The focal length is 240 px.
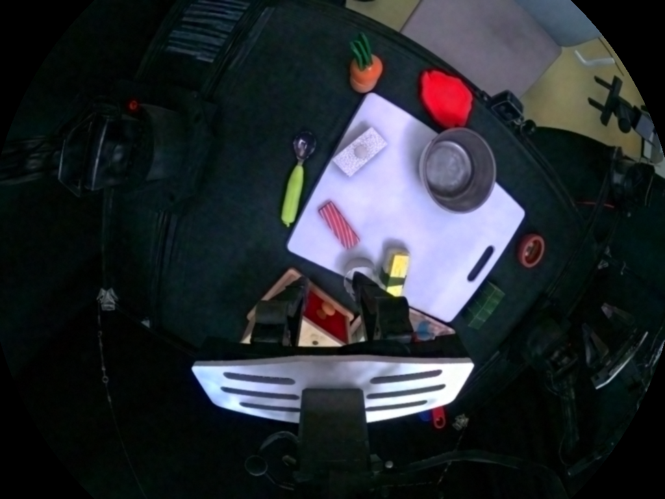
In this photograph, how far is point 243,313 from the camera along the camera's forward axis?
436 millimetres

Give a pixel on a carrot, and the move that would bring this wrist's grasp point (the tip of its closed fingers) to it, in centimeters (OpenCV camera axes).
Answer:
[373, 69], offset (4.8, -23.4, 0.2)

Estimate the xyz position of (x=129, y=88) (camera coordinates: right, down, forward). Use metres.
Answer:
(-0.352, -0.279, 0.235)

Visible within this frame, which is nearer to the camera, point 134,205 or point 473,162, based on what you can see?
point 473,162

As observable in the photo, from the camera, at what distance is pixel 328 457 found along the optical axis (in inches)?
2.64

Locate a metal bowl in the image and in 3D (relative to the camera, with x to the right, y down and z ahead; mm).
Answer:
[464, 156], at (207, -146, 314)

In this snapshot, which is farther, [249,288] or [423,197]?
[249,288]

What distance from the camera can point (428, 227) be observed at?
36.2 cm

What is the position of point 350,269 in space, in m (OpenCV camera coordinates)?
(0.027, 0.030, 0.352)

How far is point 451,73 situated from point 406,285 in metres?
0.372

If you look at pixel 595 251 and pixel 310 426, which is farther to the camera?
pixel 595 251

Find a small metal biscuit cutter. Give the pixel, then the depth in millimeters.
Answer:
(351, 263), 368 millimeters

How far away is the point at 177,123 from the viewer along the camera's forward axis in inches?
10.09

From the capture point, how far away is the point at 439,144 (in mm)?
310

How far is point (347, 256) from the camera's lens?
381 millimetres

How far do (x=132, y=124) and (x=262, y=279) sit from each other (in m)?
0.323

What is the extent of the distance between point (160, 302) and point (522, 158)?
31.71 inches

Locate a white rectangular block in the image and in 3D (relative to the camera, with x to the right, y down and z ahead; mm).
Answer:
(347, 156), at (20, -124, 301)

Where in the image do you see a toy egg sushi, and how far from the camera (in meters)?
(394, 269), 0.350 meters

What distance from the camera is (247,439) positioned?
1.196 feet

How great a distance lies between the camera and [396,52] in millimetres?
263

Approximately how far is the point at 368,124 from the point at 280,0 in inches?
10.61
